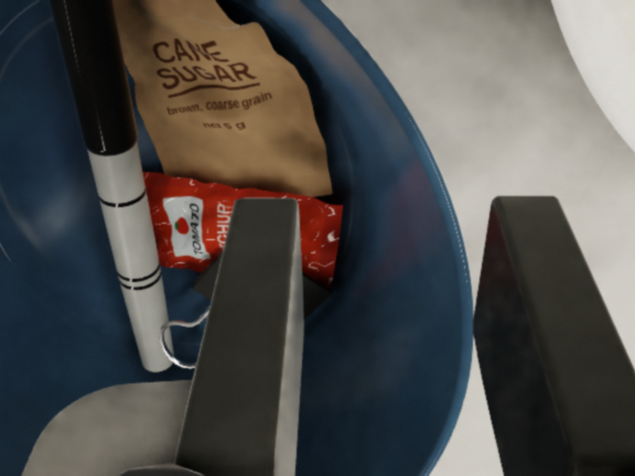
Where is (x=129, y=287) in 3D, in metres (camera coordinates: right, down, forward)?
(-0.051, 0.013, 0.195)

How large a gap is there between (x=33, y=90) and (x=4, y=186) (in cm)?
3.4

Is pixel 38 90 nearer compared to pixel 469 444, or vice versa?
pixel 38 90

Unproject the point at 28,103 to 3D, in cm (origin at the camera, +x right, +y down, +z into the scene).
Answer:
(-8.0, -3.7, 19.7)

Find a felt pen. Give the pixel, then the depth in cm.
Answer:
[149, 303], 20.0 cm

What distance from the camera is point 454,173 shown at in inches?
7.25

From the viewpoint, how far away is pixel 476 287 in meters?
0.199

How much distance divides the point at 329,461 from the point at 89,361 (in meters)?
0.089

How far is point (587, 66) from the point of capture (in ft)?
0.376

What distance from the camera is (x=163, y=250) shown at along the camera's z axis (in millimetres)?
203

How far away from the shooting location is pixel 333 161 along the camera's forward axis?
18.7 centimetres

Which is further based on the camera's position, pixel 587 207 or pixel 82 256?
pixel 82 256

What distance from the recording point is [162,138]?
0.625 feet

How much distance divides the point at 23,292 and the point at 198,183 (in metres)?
0.076

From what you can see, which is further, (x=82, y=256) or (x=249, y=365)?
(x=82, y=256)

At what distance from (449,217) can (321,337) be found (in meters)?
0.094

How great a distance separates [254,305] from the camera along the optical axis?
0.209 feet

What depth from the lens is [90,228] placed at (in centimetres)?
21.3
